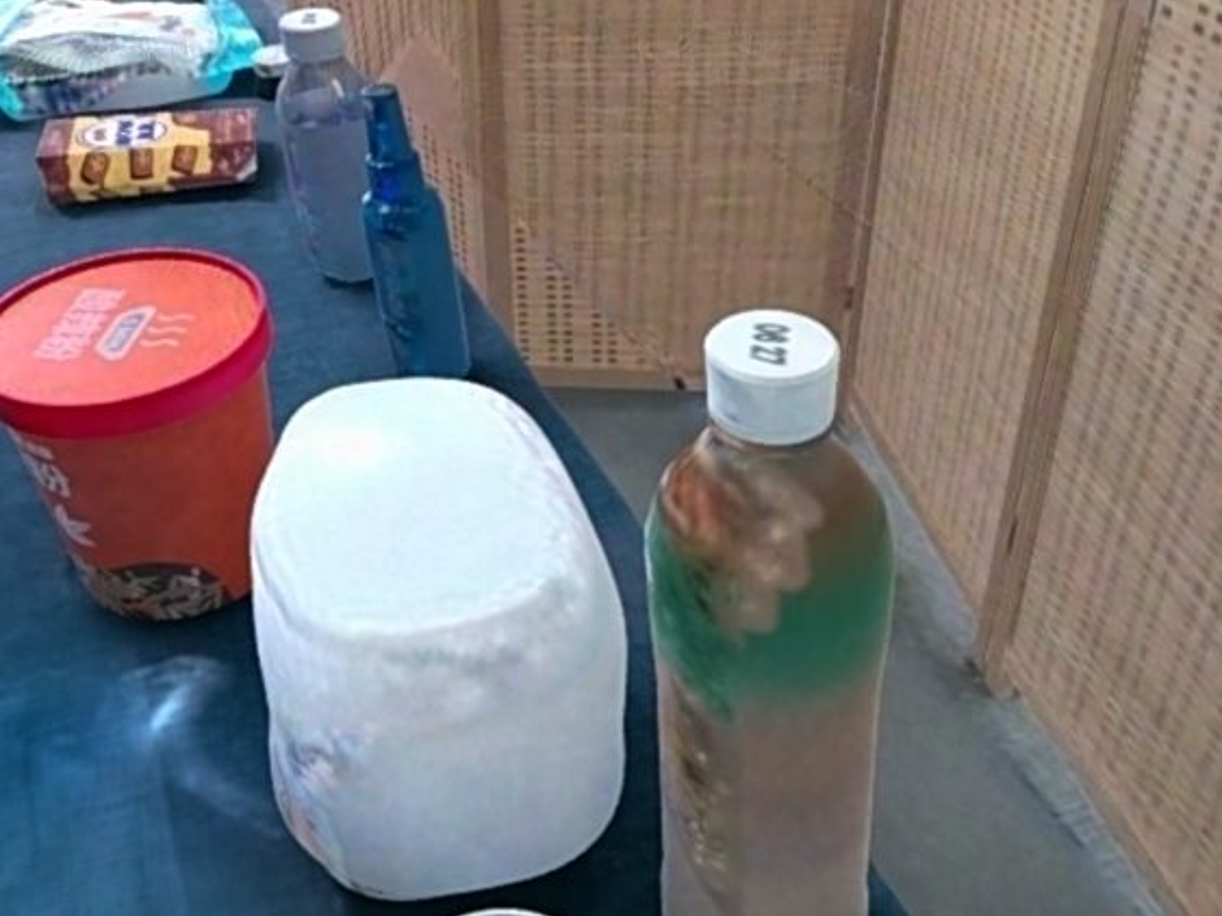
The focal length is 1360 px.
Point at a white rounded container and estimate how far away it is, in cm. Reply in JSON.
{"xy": [446, 500], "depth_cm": 41.8}
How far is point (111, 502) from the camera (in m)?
0.52
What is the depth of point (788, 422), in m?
0.31
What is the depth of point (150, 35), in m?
1.04
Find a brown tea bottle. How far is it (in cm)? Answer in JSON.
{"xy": [795, 613], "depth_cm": 31.5}
